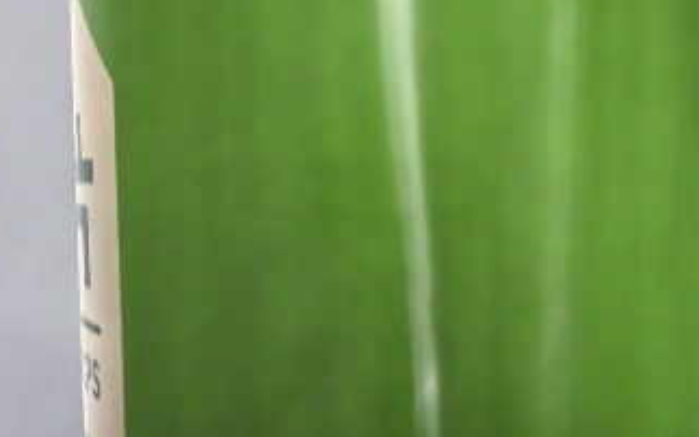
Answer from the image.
### how about point (139, 349), is it farther than 10 centimeters from the camera
no

### Point (520, 124) is how far from the camera? Answer in cm.
approx. 5.5 centimeters

### Depth estimate for point (111, 171), please. Answer in cm.
approx. 6.7 centimeters

### Compute the depth of point (81, 46) in camera coordinates. Answer in cm.
approx. 7.1 centimeters

### Can you tell if point (24, 254) is closer to the camera than point (511, 154)?
no

### What is the depth value of point (146, 104)? Answer in cm.
approx. 6.3 centimeters

